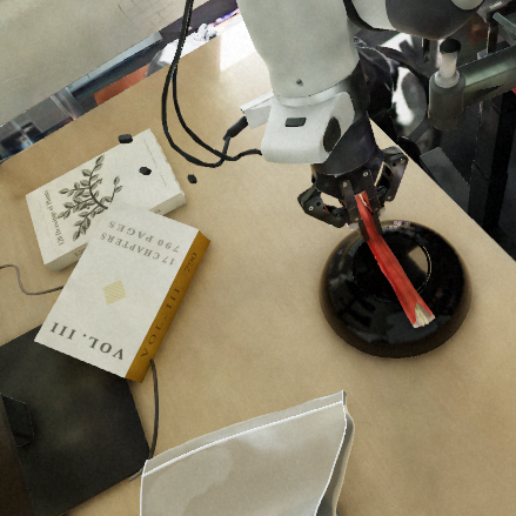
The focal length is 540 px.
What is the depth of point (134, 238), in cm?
77.3
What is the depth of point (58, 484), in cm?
67.4
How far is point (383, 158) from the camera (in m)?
0.592
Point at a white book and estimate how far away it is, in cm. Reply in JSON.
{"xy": [120, 337], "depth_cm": 71.2}
